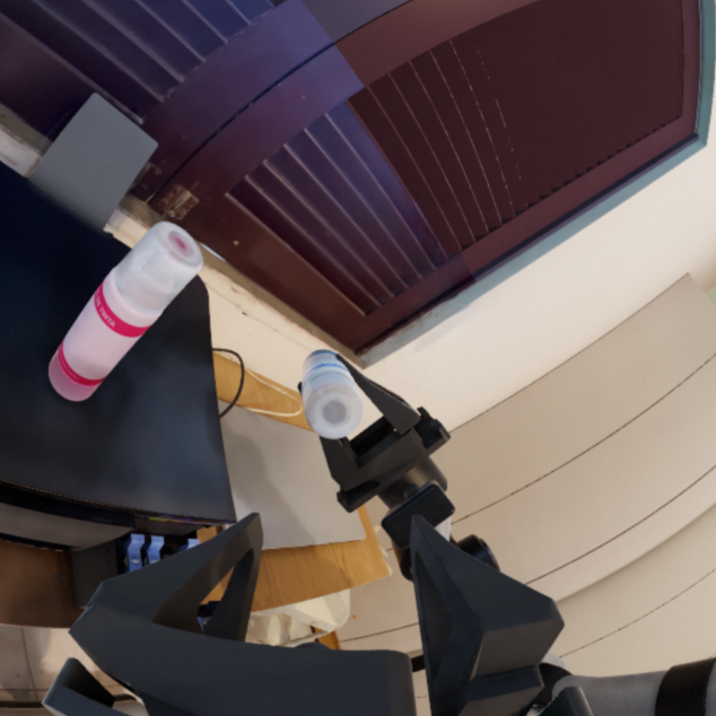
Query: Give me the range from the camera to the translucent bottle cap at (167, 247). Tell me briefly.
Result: It's roughly 148 mm from the lens.
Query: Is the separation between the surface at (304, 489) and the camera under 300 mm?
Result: no
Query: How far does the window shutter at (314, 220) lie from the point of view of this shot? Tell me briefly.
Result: 570 mm or so.
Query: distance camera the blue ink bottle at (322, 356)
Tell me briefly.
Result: 285 mm.
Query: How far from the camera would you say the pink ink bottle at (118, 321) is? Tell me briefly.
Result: The camera is 159 mm from the pink ink bottle at (118, 321).
